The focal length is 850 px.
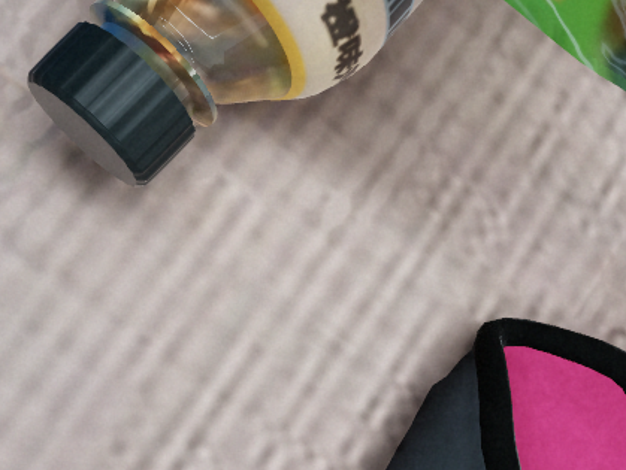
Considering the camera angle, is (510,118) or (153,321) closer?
(153,321)

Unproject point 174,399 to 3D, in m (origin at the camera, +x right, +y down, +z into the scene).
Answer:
(-0.031, 0.037, 0.193)

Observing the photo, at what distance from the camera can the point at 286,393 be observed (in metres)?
0.201

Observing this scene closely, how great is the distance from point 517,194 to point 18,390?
131 mm

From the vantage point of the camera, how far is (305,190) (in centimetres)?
20.7

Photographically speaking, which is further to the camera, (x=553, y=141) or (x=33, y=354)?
(x=553, y=141)

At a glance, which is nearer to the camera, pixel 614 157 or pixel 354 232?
pixel 354 232

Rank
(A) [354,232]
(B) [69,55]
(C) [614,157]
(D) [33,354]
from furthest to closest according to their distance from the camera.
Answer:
(C) [614,157], (A) [354,232], (D) [33,354], (B) [69,55]

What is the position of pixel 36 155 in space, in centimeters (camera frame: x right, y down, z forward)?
(-6.2, -1.8, 19.0)

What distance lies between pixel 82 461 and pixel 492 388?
91 mm

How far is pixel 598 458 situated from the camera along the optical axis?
21.7cm

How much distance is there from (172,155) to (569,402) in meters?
0.119

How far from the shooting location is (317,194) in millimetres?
208

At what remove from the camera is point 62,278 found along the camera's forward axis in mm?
189

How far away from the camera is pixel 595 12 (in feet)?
0.445

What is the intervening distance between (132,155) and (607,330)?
0.137 meters

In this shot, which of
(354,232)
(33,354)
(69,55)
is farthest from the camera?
(354,232)

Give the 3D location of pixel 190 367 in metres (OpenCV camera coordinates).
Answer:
(-0.028, 0.030, 0.195)

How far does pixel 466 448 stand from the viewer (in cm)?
18.7

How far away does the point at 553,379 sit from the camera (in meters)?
0.215

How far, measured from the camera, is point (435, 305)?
213mm

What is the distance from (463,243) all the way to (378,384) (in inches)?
1.63
